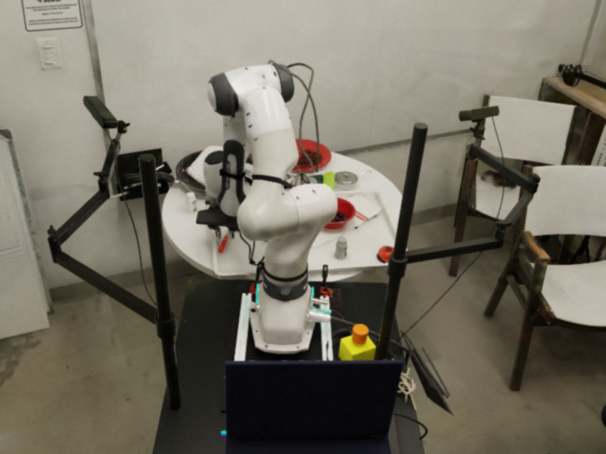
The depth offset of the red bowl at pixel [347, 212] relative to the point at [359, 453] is ninety-nine centimetres.
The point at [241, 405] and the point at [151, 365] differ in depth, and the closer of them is the point at [241, 405].
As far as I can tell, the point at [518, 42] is three hundred nine centimetres from the camera.
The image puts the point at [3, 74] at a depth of two hundred twenty-five centimetres.
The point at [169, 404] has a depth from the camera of one hundred fifty centimetres.
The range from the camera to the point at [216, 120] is two hundred sixty-seven centimetres.
